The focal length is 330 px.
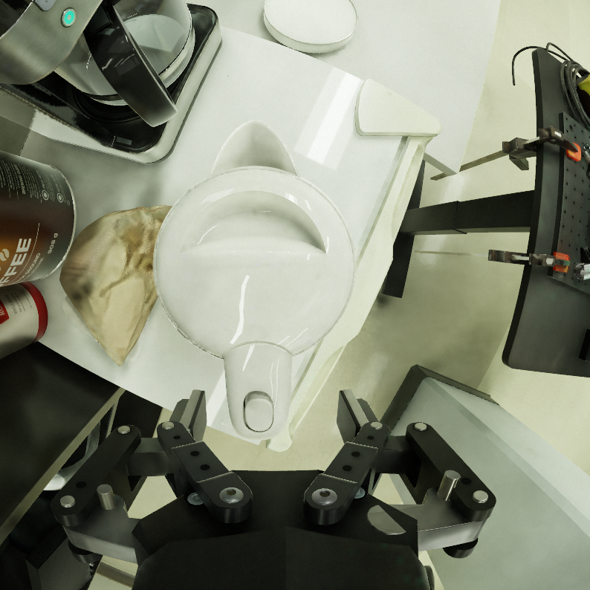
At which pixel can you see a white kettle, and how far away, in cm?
(244, 302), 15.7 cm

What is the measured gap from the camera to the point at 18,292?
0.996ft

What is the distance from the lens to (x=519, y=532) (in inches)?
20.78

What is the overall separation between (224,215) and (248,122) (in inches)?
2.19

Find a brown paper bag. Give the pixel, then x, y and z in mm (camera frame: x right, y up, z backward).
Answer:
[98, 257], at (-191, 37, -282)

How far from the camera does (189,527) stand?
73 millimetres

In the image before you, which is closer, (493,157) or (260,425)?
(260,425)

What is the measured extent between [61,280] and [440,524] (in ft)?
1.230

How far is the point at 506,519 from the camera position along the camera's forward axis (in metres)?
0.587

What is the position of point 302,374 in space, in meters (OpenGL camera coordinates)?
(0.011, -0.099, -0.409)

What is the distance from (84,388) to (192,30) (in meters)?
0.434

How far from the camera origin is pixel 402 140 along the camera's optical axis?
0.373 metres

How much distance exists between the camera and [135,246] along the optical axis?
0.981 feet

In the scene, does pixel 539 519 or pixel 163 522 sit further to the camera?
pixel 539 519

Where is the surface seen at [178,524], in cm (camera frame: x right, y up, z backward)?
(-3.1, -6.5, -7.3)

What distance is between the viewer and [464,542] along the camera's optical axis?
0.247 feet

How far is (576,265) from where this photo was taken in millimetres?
429

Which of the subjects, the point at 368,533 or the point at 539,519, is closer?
the point at 368,533

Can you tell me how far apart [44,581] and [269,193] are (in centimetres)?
93.6

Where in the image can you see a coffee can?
(44,232)
